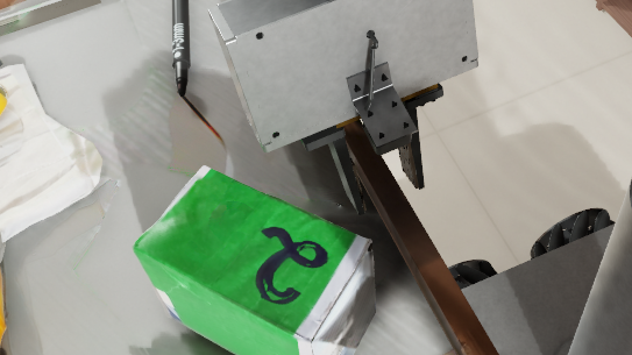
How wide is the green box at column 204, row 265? That'd be about 6.0 inches.
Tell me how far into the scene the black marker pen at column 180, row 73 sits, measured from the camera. Looks like 26.4 inches.
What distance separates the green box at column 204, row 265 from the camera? Maybe 18.3 inches.
